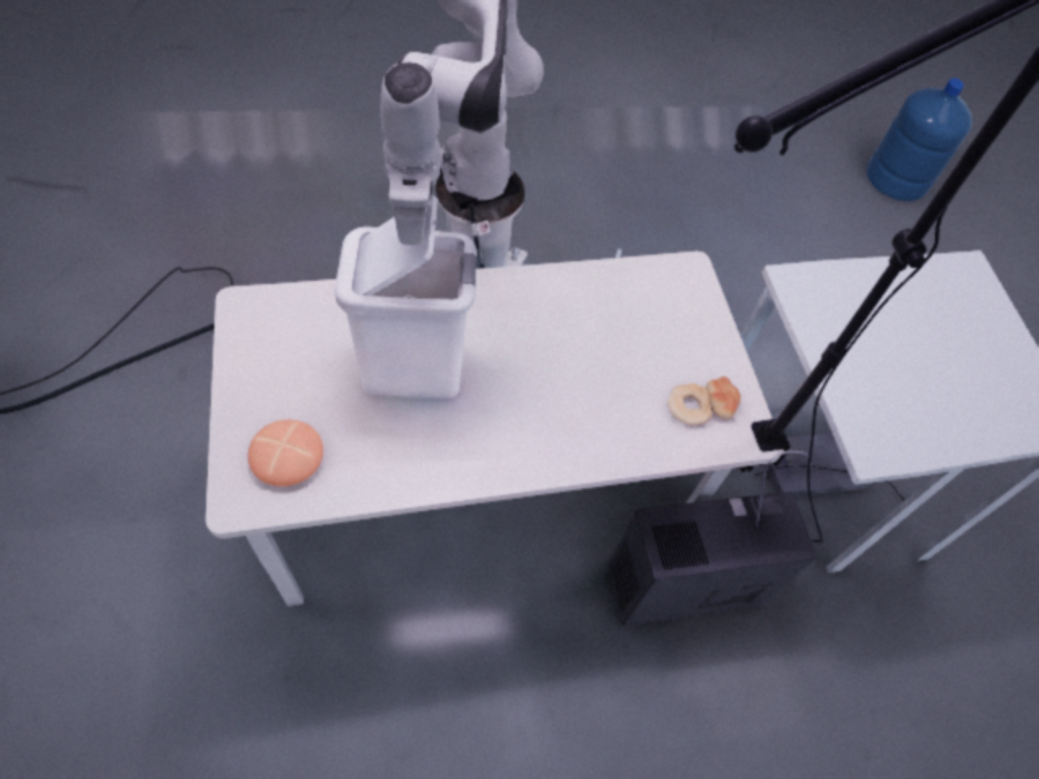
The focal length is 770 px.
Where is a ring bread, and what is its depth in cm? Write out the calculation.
Pixel: (698, 414)
Edge pixels: (667, 404), (709, 404)
Apparent size = 709 - 667 = 42 px
Physical size ≈ 9.4 cm
Depth = focal length × physical size / apparent size = 770 × 9.4 / 42 = 172.3 cm
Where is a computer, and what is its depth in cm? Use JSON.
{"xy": [732, 550], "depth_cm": 192.3}
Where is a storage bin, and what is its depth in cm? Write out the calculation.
Pixel: (405, 330)
Edge pixels: (334, 292), (473, 298)
Apparent size = √((473 - 334)² + (298 - 292)²) = 139 px
Physical size ≈ 25.1 cm
Depth = focal length × physical size / apparent size = 770 × 25.1 / 139 = 139.0 cm
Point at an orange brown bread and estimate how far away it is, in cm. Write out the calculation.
Pixel: (724, 403)
Edge pixels: (720, 376), (728, 418)
Apparent size = √((728 - 720)² + (418 - 376)²) = 43 px
Physical size ≈ 9.9 cm
Depth = focal length × physical size / apparent size = 770 × 9.9 / 43 = 177.3 cm
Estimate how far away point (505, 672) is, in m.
2.127
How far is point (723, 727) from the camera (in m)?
2.098
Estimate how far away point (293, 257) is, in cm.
284.1
